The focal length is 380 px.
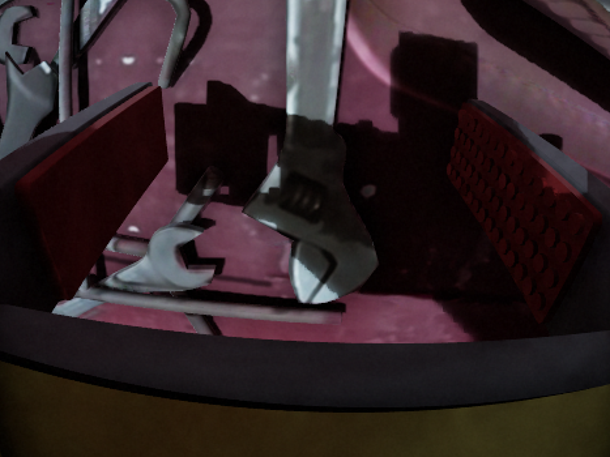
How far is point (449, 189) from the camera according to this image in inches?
5.65

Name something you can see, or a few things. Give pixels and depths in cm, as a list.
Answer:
- adjustable wrench (338, 244): 14.5 cm
- grey open-end wrench (146, 276): 14.9 cm

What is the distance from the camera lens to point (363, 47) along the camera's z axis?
12.1 centimetres

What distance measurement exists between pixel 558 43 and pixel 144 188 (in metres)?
0.156

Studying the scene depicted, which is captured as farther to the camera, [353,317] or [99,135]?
[353,317]

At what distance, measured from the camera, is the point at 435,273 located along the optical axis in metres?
0.160

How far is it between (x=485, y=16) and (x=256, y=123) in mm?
94

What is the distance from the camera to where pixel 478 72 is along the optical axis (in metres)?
0.123

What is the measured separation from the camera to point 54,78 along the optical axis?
0.114m

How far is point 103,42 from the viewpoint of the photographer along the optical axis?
0.117 meters

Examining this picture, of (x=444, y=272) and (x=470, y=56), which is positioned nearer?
(x=470, y=56)

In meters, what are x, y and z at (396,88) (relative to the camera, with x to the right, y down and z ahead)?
(0.033, -0.050, 0.127)

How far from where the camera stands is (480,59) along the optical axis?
0.398 ft

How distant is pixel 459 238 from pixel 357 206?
0.155 ft

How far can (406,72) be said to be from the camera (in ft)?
0.408

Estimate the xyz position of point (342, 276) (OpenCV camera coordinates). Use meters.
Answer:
(0.015, 0.019, 0.151)

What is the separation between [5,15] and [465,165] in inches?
6.93

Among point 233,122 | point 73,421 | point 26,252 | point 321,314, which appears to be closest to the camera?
point 73,421
